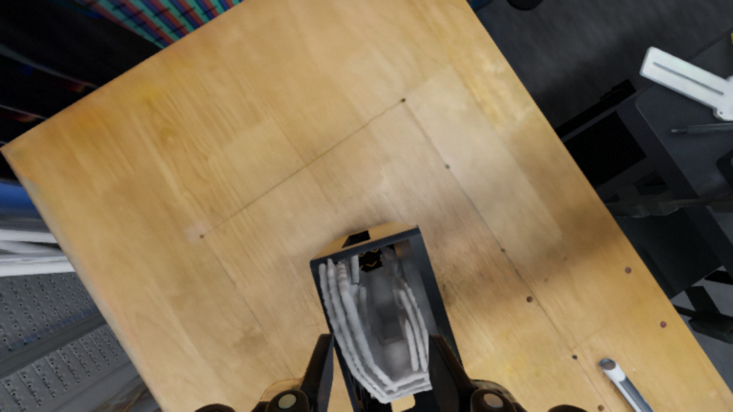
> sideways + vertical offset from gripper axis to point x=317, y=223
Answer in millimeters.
left: 68 mm, then up: 53 mm
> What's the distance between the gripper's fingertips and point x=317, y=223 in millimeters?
about 196 mm
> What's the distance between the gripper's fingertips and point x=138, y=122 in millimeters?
about 383 mm
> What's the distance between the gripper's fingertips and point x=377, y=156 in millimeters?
about 225 mm
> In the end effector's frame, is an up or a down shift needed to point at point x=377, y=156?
up
